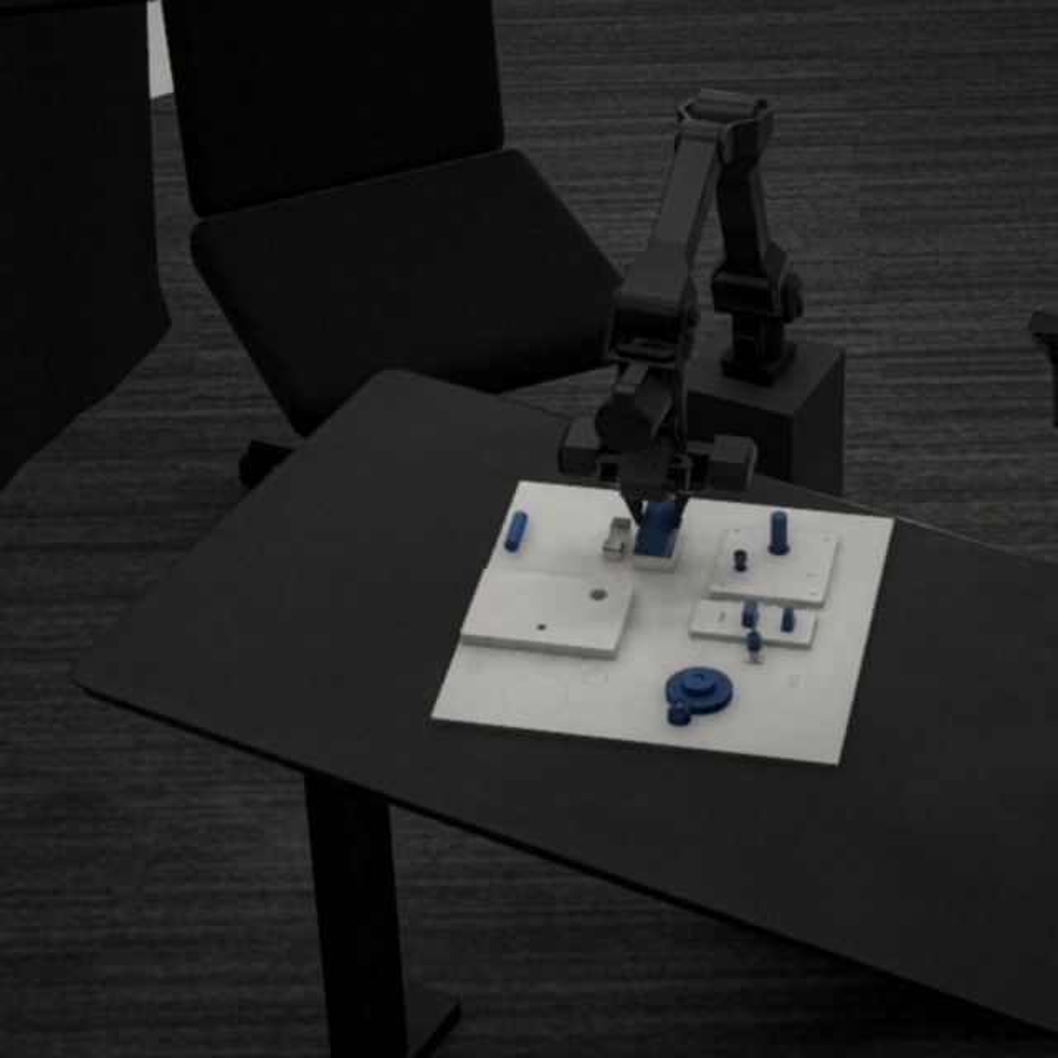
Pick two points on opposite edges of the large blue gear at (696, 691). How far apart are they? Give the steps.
True span: about 6.1 cm
Opposite edges: (666, 691), (732, 691)
Span in the image = 732 - 666 = 66 px
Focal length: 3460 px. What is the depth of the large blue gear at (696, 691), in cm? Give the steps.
Distance from the camera = focal length * true span / span in the image = 3460 * 6.1 / 66 = 319.8 cm
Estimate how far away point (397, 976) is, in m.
3.82
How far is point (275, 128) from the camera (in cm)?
451.7
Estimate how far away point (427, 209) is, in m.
4.52
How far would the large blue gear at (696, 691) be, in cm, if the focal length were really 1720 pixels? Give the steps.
Distance from the camera = focal length * true span / span in the image = 1720 * 6.1 / 66 = 159.0 cm
